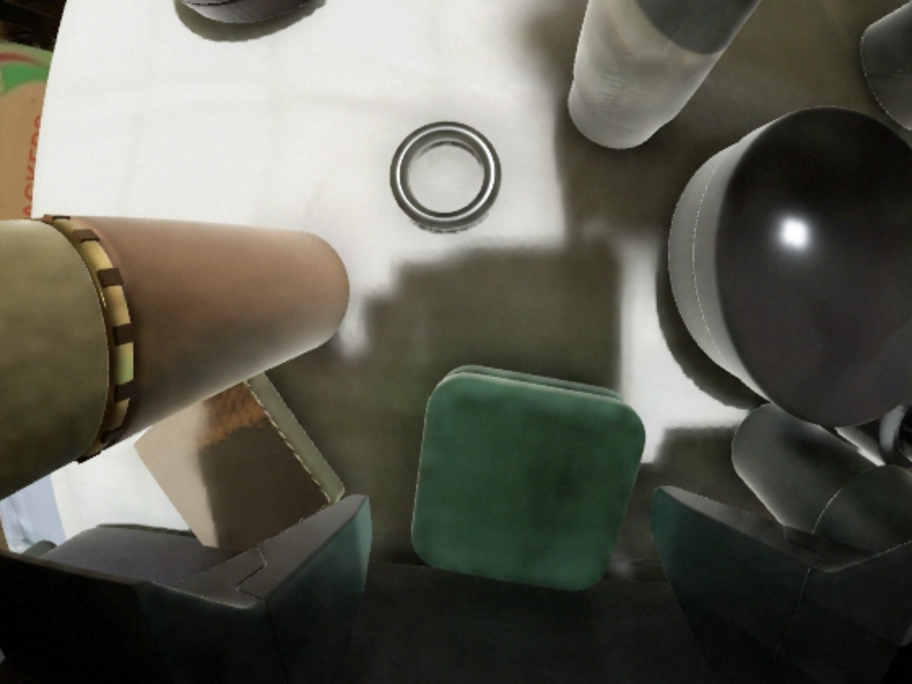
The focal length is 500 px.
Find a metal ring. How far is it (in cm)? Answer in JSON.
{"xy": [467, 138], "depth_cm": 11.1}
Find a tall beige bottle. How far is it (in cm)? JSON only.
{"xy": [173, 332], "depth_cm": 5.9}
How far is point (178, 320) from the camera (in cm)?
6.0
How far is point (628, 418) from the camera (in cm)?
10.8
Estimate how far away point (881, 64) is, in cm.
8.0
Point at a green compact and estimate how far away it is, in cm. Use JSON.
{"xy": [524, 480], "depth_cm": 11.5}
